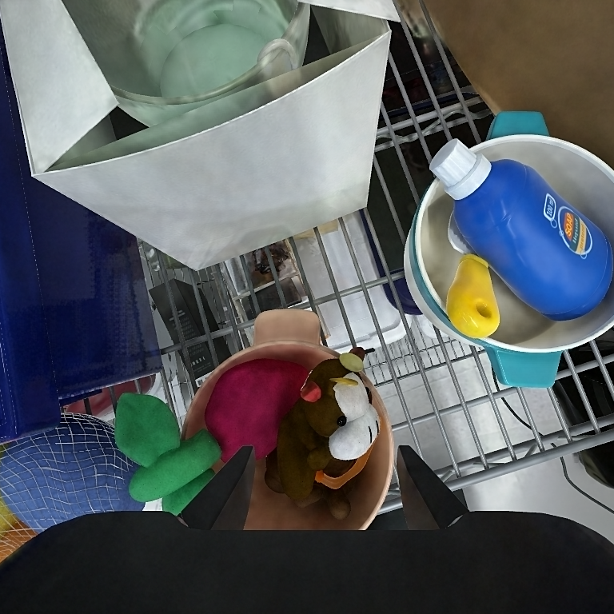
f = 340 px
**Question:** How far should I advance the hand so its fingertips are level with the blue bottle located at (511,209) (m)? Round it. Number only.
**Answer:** 0.08

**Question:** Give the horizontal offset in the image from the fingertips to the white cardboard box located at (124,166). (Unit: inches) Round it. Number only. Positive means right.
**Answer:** -3

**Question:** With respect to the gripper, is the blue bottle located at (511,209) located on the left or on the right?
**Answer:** right

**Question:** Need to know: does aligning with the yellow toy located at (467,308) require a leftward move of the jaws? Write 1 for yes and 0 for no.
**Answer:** 0

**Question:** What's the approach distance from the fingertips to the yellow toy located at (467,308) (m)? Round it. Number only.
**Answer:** 0.06

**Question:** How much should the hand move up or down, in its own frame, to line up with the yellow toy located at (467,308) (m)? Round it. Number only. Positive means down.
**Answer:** -0.04

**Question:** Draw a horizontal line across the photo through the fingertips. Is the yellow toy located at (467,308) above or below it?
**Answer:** above

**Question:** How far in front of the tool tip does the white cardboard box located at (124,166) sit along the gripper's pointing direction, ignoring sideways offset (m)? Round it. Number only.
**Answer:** 0.03

